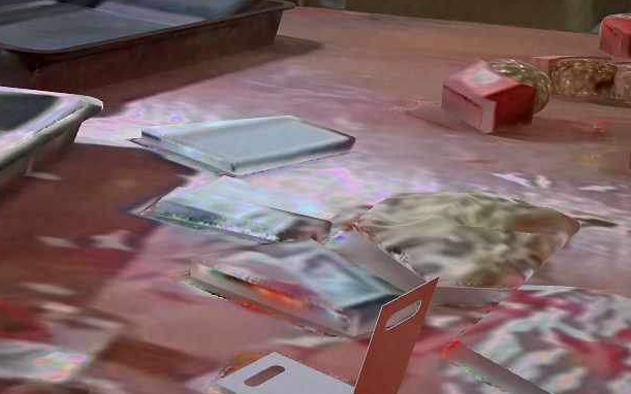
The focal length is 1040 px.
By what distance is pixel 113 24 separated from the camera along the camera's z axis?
126.4cm

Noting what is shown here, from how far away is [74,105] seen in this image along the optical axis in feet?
2.672

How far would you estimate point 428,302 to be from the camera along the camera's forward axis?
0.434 metres

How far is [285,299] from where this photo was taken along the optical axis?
21.44 inches

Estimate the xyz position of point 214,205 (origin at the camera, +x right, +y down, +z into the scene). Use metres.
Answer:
(-0.065, 0.006, 0.667)

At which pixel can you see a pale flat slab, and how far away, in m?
[249, 219], 0.648 m

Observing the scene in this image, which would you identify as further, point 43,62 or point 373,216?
point 43,62

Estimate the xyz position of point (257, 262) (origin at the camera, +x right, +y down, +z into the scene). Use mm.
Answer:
(-32, 36, 574)

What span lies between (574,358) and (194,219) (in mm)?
269

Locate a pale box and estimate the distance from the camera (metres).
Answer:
(259,140), 0.803 metres

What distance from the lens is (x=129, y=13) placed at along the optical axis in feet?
4.381

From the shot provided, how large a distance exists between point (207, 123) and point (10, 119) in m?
0.155

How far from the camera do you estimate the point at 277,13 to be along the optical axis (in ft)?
3.946

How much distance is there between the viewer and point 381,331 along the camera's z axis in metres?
0.410

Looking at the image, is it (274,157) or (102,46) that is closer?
(274,157)

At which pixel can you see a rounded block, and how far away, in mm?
(572, 70), 1024 mm

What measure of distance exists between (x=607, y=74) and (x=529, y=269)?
50.9 cm

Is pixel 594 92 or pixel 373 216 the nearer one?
pixel 373 216

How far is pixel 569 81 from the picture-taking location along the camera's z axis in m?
1.026

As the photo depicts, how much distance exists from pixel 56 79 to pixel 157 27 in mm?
352
